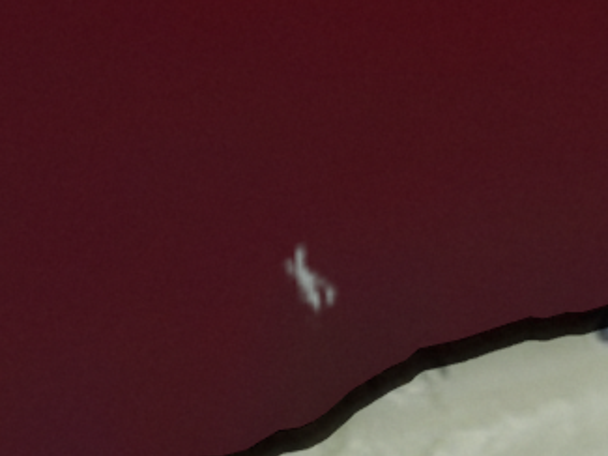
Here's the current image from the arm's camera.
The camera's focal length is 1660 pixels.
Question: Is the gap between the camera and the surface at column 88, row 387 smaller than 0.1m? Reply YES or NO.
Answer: NO

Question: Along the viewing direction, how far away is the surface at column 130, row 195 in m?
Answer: 0.205m

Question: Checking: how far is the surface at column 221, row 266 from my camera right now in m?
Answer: 0.197m

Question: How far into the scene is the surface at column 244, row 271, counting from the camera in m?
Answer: 0.197m

